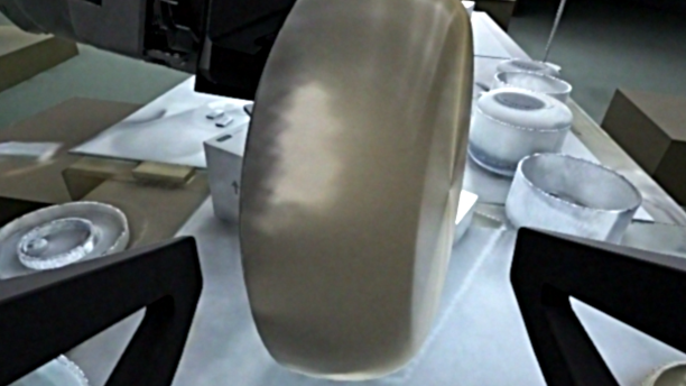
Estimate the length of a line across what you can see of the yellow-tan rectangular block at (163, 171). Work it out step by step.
True span ≈ 8.1 cm
Edge pixels: (134, 168), (193, 176)
Span in pixels = √((193 - 134)² + (176 - 168)²) = 60 px
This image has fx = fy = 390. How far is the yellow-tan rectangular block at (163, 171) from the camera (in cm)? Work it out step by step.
Distance from the camera = focal length × true span / span in pixels = 390 × 8.1 / 60 = 52.6 cm
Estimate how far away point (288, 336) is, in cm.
9.5
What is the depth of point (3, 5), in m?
0.503
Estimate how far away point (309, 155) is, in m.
0.080
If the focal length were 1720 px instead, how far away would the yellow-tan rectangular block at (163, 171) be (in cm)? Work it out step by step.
Distance from the camera = focal length × true span / span in pixels = 1720 × 8.1 / 60 = 232.2 cm
